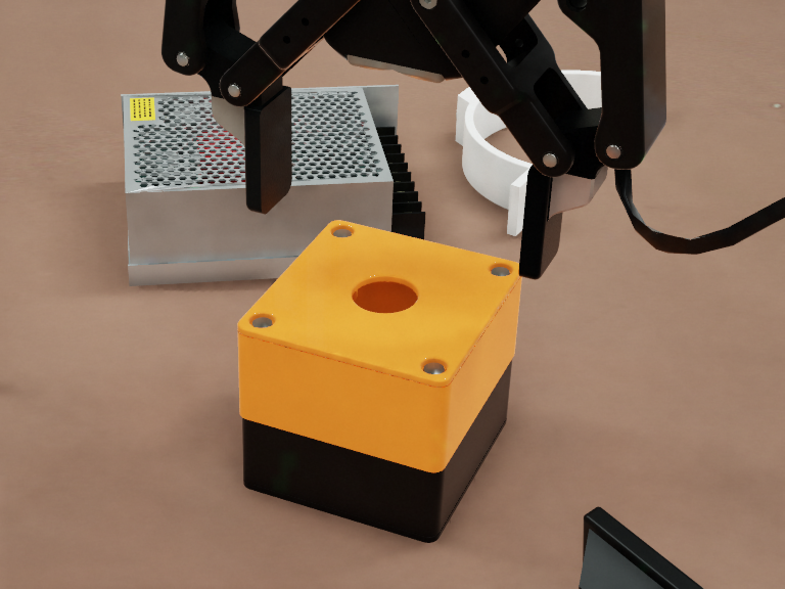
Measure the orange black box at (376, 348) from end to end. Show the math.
Real size: about 9.9 cm
Edges: (337, 516), (404, 235)
Size in pixels = sqrt((404 - 337)^2 + (516 - 235)^2) = 289 px
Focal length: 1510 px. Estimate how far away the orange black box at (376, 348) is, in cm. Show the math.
Distance = focal length * real size / size in pixels = 1510 * 9.9 / 289 = 51.7 cm
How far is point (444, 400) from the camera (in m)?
0.460
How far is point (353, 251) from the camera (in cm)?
51.7
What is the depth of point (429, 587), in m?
0.474
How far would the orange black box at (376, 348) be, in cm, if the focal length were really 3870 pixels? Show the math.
Distance = focal length * real size / size in pixels = 3870 * 9.9 / 289 = 132.6 cm
